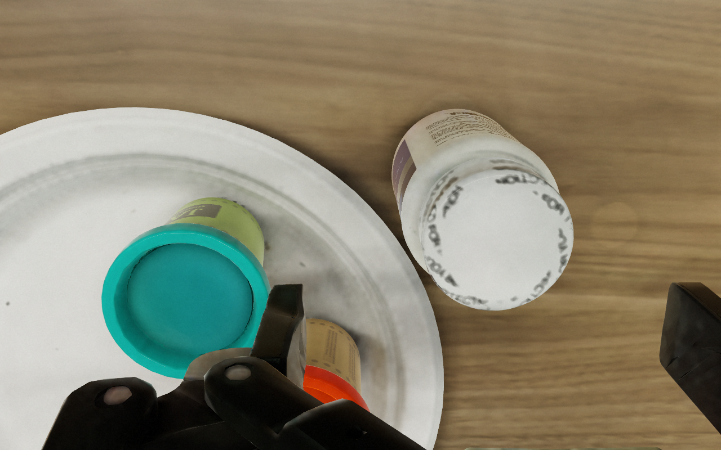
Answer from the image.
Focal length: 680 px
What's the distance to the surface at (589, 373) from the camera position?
280 millimeters

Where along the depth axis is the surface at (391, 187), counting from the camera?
255 millimeters

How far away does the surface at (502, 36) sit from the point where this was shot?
238 millimeters

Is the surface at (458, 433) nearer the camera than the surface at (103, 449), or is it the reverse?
the surface at (103, 449)

